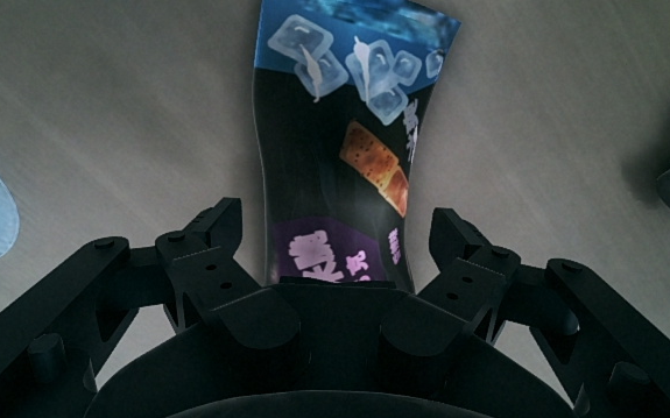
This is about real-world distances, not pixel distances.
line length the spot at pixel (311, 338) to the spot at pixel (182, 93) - 6.1 inches
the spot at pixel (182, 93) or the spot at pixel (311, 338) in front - the spot at pixel (311, 338)
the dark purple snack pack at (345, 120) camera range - 5.9 inches
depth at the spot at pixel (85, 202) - 7.6 inches
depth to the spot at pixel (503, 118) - 6.9 inches
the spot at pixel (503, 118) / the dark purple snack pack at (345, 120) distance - 3.6 inches
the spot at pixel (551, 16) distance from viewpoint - 6.2 inches
